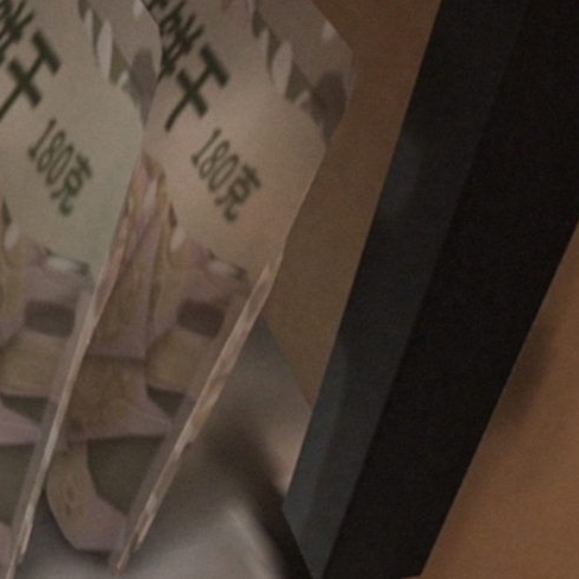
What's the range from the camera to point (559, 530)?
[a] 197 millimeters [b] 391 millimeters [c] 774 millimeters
[b]
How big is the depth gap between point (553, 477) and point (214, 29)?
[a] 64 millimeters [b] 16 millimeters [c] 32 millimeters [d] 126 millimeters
[a]
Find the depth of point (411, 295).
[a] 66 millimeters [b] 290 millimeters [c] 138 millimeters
[b]
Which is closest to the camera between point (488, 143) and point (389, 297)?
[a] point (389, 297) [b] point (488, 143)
[b]
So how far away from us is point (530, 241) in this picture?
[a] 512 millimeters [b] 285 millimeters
[b]
